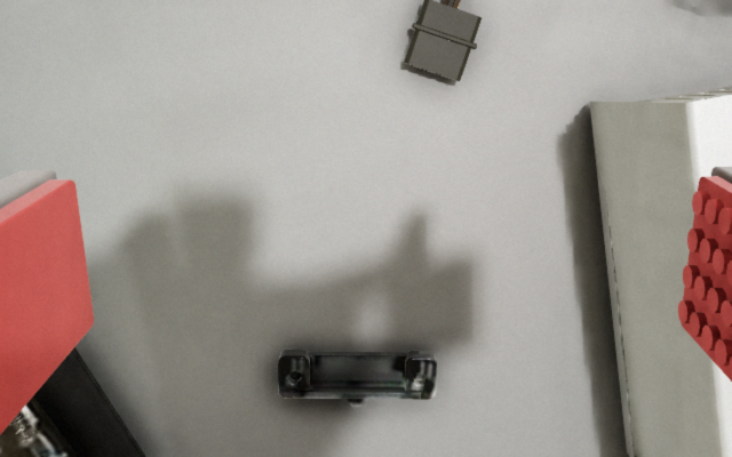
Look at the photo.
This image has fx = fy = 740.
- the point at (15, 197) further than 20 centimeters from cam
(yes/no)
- no
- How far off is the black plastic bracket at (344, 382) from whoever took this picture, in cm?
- 28.4 centimeters
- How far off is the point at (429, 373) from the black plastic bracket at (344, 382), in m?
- 0.033 meters
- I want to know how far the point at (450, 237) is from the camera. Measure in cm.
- 28.1 centimeters
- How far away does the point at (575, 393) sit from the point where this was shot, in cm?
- 29.2 centimeters
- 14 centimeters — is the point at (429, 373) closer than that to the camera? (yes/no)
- no
